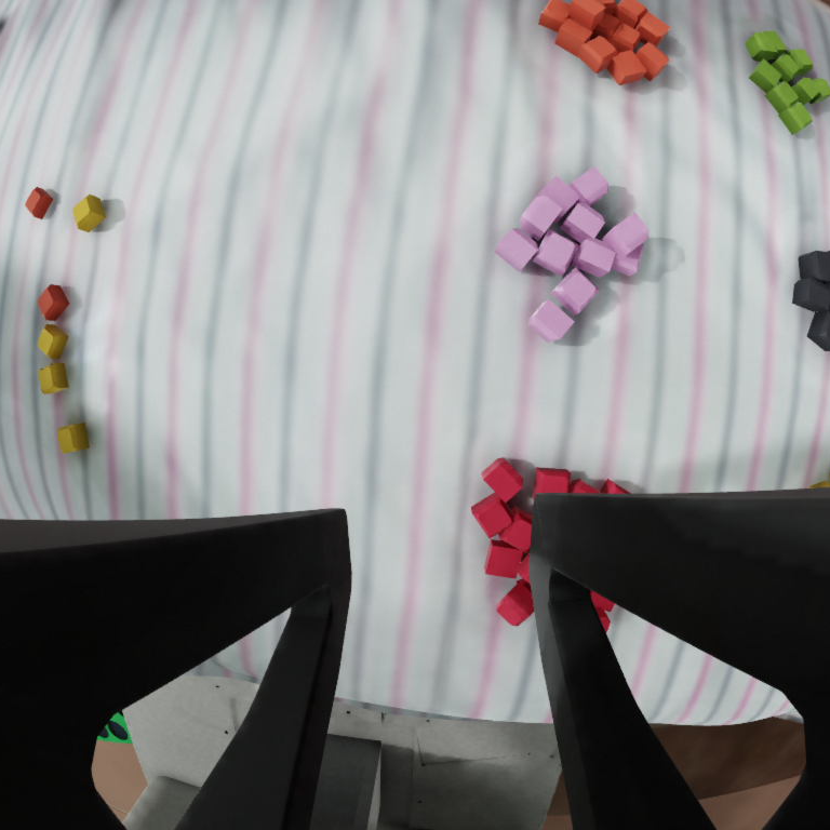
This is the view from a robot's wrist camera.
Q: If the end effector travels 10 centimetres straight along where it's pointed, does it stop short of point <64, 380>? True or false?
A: False
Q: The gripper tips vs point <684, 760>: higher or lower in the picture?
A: Higher
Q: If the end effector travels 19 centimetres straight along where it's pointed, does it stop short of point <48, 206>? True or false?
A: False
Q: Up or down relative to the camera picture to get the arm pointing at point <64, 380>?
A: up
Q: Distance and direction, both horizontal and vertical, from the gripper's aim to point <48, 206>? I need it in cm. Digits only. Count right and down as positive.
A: [-16, -9]
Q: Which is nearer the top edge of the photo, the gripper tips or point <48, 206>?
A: Point <48, 206>
